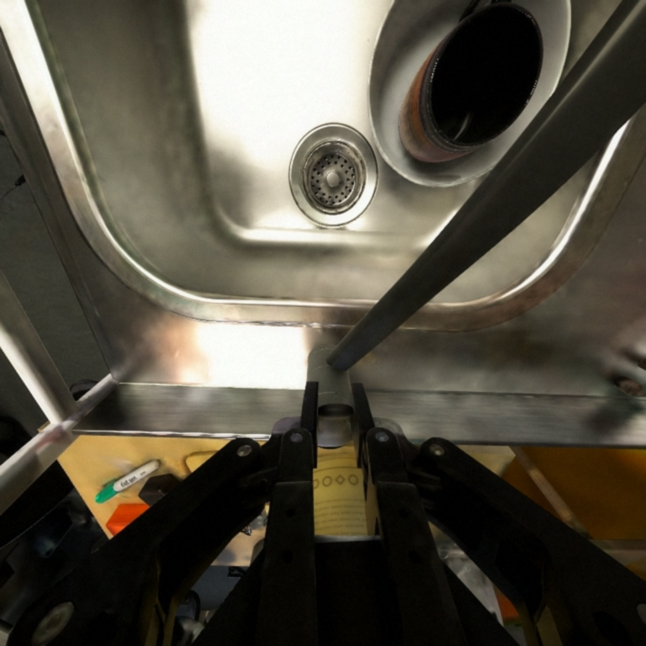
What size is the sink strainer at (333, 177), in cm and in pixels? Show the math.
Real size ≈ 8.2 cm
Opposite edges: (302, 177), (364, 177)
Size in pixels = 364 − 302 = 62 px
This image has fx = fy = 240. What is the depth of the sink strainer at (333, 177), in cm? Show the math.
Distance from the camera = focal length × real size / size in pixels = 240 × 8.2 / 62 = 31.7 cm
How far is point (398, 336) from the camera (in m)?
0.26
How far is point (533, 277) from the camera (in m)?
0.23
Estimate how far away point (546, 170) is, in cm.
8.5
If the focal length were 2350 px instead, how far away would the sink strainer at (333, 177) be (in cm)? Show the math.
Distance from the camera = focal length × real size / size in pixels = 2350 × 8.2 / 62 = 310.8 cm
